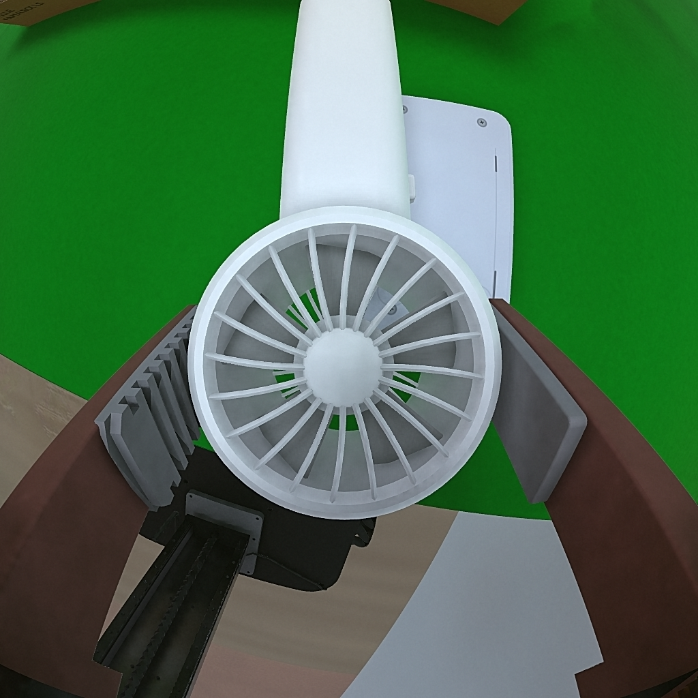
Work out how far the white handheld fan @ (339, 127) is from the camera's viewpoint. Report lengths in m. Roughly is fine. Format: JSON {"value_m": 0.07}
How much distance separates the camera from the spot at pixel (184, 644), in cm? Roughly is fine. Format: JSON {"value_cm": 34}
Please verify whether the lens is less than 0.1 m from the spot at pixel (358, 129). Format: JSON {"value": true}
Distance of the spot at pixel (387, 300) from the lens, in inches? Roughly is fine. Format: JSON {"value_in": 5}
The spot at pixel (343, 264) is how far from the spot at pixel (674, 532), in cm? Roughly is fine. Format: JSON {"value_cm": 7}
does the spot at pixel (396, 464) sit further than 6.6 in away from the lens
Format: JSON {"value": false}
